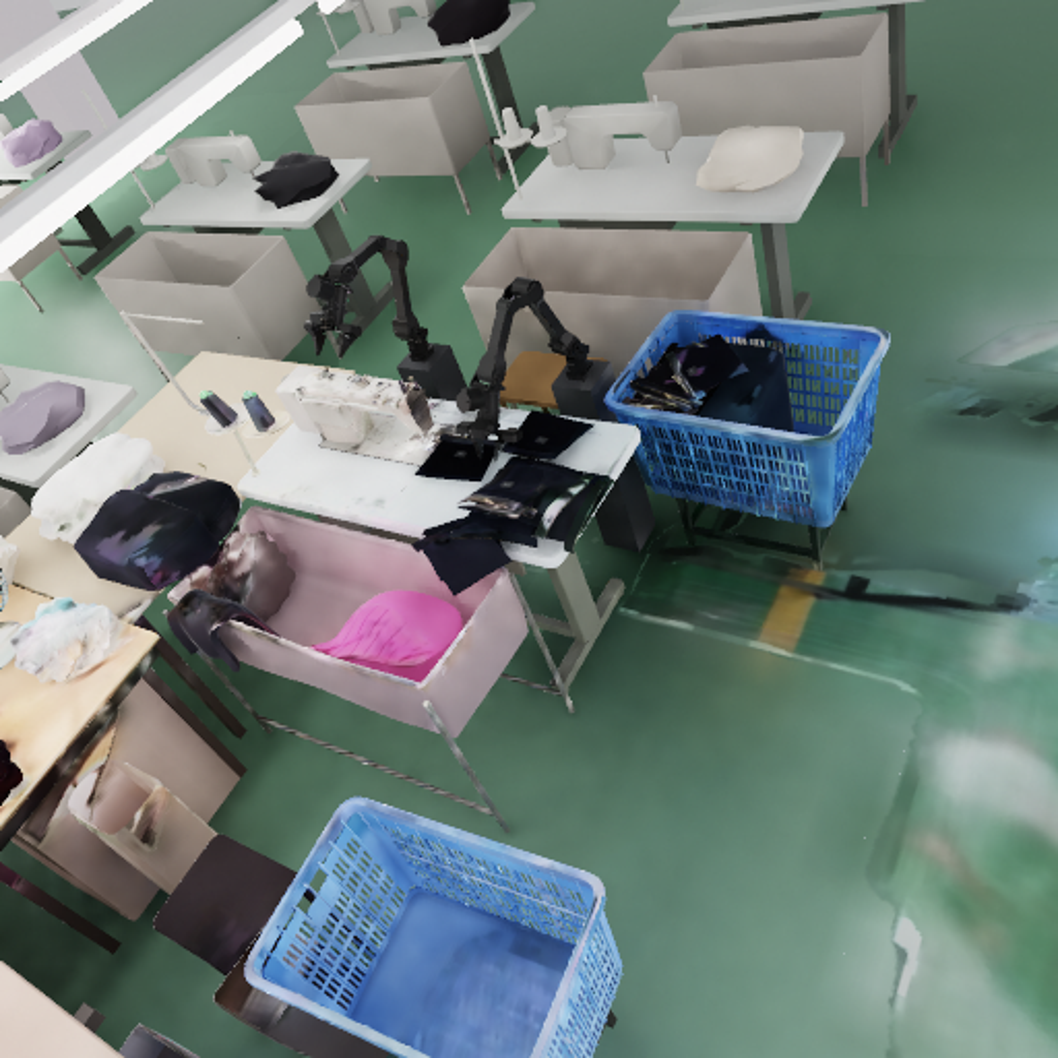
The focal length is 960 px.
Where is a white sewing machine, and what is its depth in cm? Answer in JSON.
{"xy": [333, 418], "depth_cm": 289.2}
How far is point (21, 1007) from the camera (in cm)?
202.4
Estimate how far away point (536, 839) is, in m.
2.749
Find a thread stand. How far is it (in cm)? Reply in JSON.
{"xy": [282, 420], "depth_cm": 276.9}
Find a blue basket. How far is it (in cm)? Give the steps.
Position in the image: (813, 482)
Edge pixels: (613, 386), (871, 432)
Apparent size = sqrt((871 - 613)^2 + (432 - 386)^2) = 262 px
True size ≈ 77.7 cm
Distance = focal length * true size / apparent size = 960 * 77.7 / 262 = 284.7 cm
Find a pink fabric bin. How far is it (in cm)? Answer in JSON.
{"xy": [461, 682], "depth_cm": 247.6}
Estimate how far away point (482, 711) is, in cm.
310.7
